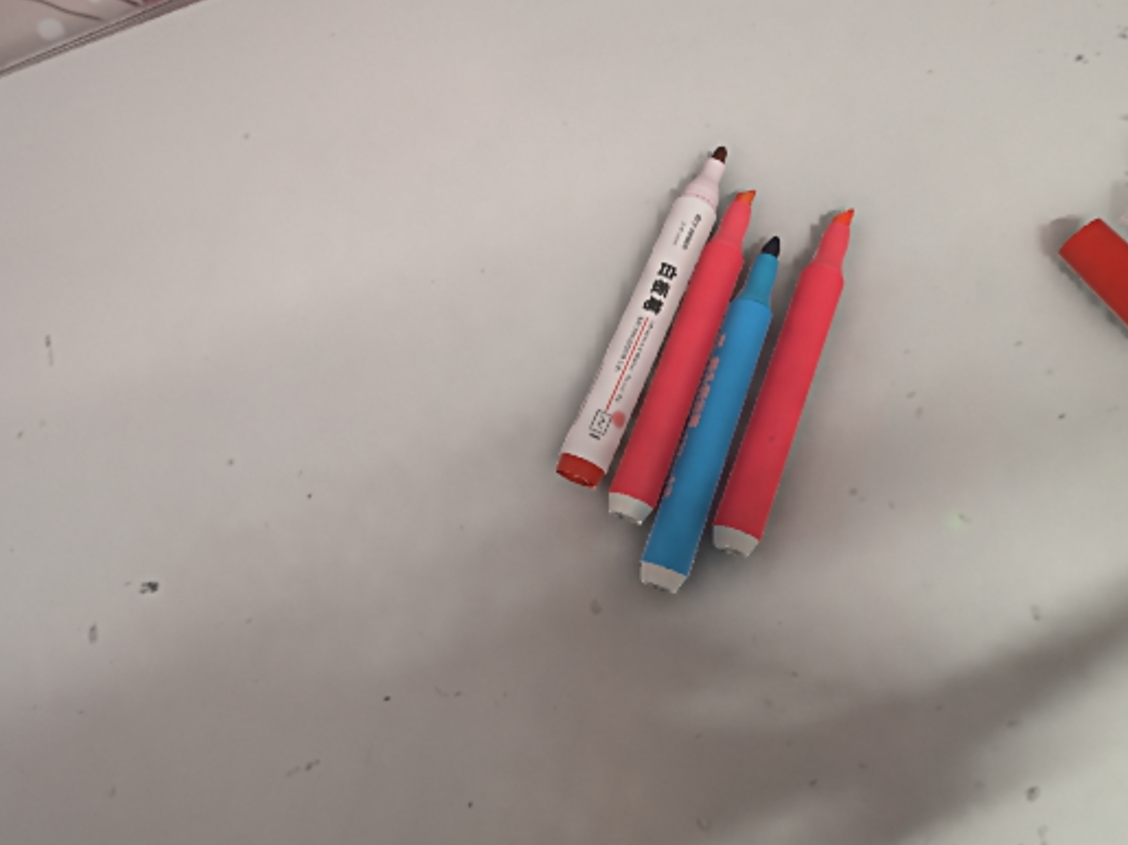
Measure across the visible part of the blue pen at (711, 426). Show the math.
Real span ≈ 12.4 cm
Edge pixels: (657, 588), (775, 236)
Apparent span = √((775 - 657)² + (588 - 236)²) = 371 px
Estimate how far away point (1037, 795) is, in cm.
22.2
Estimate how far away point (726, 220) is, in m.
0.274
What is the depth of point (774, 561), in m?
0.250
